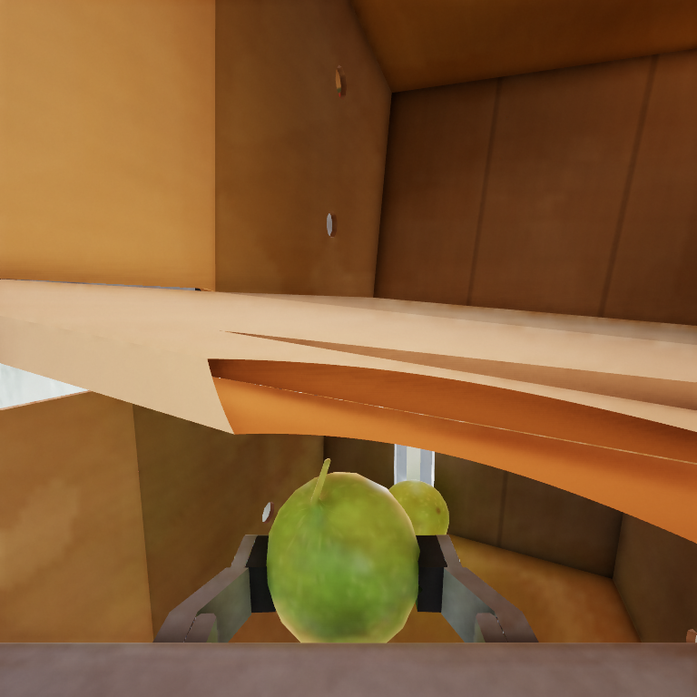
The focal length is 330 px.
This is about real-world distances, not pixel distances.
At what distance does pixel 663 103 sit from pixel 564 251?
0.100m

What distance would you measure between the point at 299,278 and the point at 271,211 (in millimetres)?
39

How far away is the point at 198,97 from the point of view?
0.106 meters

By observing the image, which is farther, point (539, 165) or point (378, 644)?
point (539, 165)

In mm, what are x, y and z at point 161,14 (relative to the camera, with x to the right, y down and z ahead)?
(-52, -94, 93)

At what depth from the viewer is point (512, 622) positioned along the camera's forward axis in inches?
3.54

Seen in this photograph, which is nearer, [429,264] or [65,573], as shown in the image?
[65,573]

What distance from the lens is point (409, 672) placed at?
2.78 inches

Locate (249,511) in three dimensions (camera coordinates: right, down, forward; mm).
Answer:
(-69, 114, 231)

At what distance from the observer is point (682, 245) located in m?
0.214

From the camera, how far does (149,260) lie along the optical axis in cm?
9.9

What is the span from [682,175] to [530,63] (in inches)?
4.81

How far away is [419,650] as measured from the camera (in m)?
0.076

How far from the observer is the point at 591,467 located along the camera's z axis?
1.7cm

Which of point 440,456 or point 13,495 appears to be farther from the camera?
point 440,456

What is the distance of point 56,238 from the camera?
78 mm

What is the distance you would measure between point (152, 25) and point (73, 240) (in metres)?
0.064

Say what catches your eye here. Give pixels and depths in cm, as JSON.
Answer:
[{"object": "round green fruit", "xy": [340, 579], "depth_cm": 9.4}]
